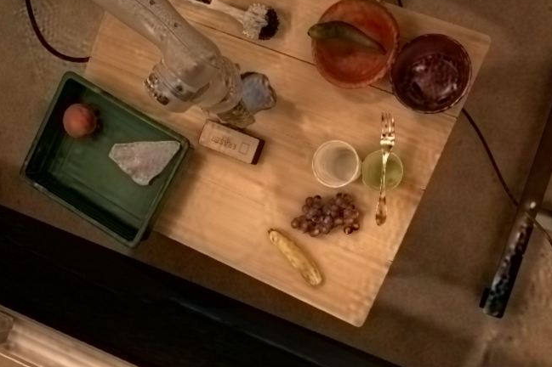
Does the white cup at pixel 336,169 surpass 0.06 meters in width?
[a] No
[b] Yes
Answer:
b
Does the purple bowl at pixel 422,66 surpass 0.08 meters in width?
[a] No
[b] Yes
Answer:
b
